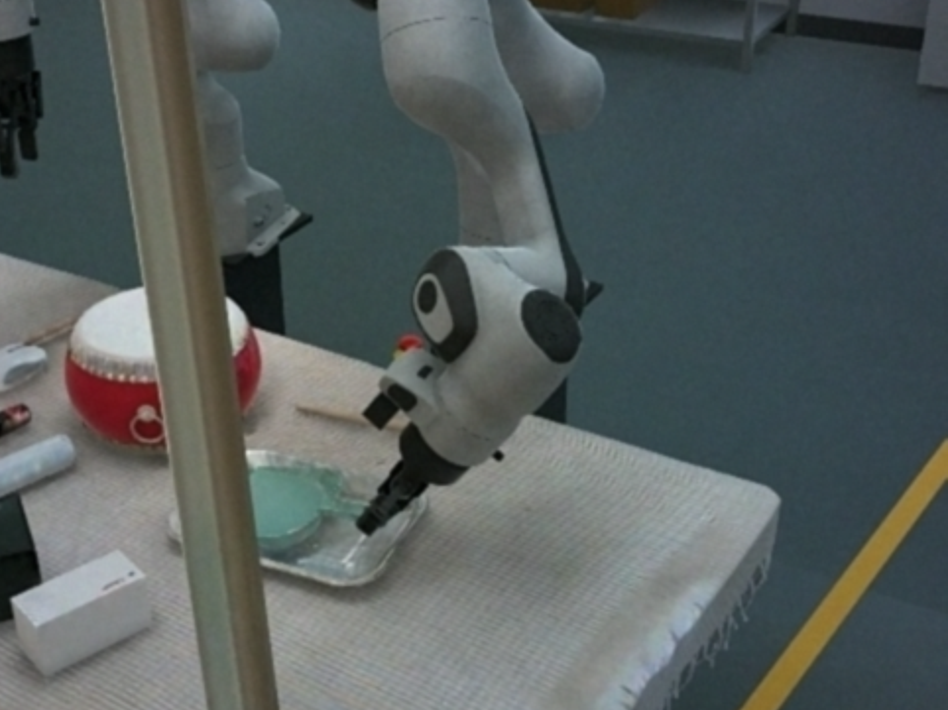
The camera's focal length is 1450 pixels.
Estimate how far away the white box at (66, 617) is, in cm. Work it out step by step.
Real size ≈ 13.5 cm
Opposite edges: (19, 641), (145, 580)
Apparent size = √((145 − 19)² + (641 − 580)²) = 140 px
Depth = focal length × real size / apparent size = 1450 × 13.5 / 140 = 139.8 cm
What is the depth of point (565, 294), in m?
1.403
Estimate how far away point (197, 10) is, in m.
2.017
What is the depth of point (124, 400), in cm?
167.5
